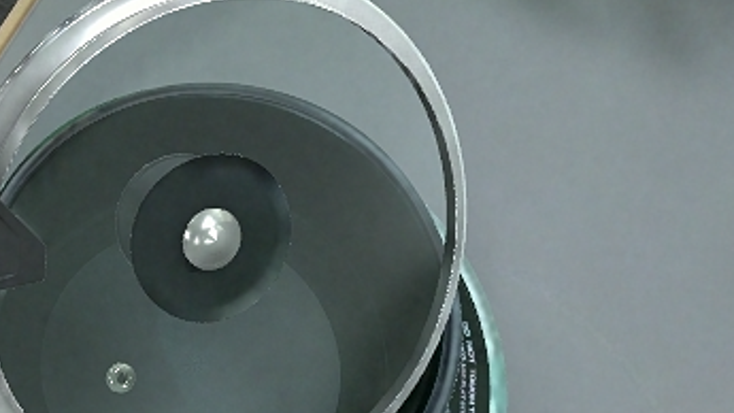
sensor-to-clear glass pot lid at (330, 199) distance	504 millimeters
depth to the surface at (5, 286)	418 millimeters
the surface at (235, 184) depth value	486 millimeters
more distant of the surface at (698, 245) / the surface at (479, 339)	the surface at (698, 245)
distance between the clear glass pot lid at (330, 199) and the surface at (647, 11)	419 millimeters
